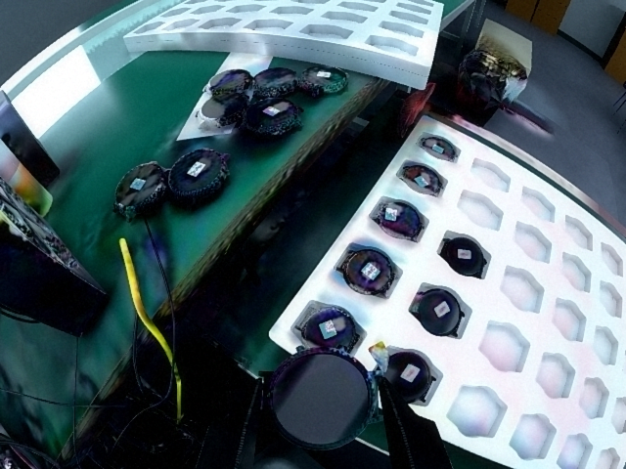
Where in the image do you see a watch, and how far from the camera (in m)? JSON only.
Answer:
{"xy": [445, 152], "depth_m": 0.329}

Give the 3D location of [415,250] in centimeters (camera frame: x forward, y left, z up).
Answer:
(26.3, -9.7, -1.5)

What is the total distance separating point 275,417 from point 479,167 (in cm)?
37.0

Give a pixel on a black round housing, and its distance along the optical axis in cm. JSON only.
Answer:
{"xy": [428, 308], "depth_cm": 23.6}

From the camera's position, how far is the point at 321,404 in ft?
0.338

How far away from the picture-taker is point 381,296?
10.04 inches

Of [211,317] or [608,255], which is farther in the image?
[211,317]

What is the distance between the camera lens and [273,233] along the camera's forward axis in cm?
103.3

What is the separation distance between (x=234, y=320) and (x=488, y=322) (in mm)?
254

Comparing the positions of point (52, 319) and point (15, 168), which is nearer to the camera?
point (52, 319)

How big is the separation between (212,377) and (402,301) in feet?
2.546

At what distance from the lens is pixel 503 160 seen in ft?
1.059

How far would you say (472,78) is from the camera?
1.133 meters

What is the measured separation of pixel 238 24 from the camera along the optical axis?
0.292 metres

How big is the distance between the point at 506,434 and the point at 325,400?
8.23 inches

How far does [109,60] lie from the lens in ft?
1.135

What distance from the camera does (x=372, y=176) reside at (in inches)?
14.55

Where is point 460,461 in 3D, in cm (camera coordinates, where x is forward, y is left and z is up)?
(20.1, -14.9, -23.0)

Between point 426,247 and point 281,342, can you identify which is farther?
point 426,247
